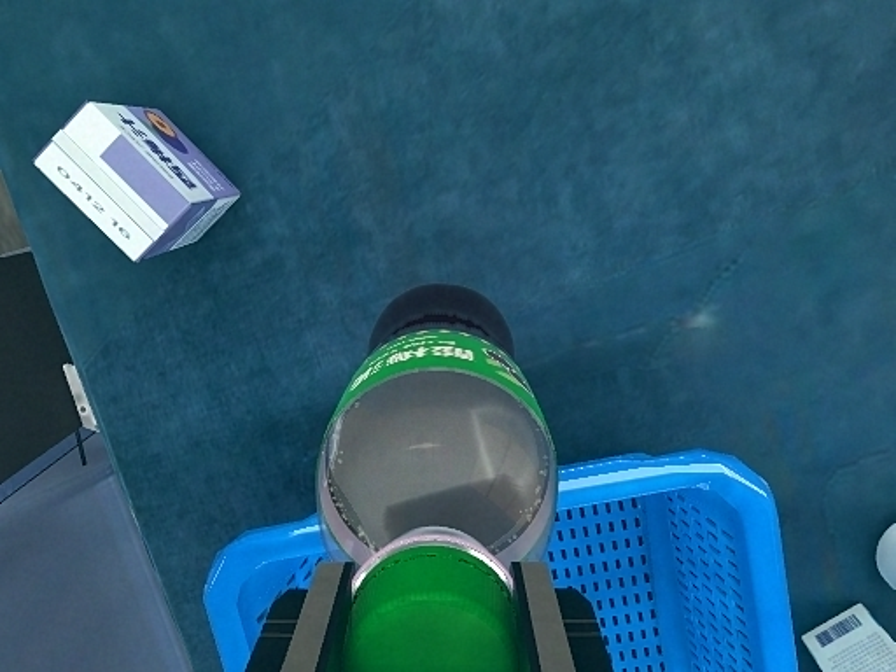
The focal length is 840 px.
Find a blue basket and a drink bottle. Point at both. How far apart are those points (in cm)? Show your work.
Blue basket: pixel (700, 471), depth ≈ 37.4 cm
Drink bottle: pixel (427, 466), depth ≈ 17.8 cm
Offset in the image plane ≈ 12.1 cm
Depth offset = 37.4 - 17.8 = 19.6 cm
Straight-line distance = √(offset in the image plane² + depth offset²) = √(12.1² + 19.6²) = 23.0 cm
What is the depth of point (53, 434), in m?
0.619
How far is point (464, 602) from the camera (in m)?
0.136
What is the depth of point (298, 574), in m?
0.459
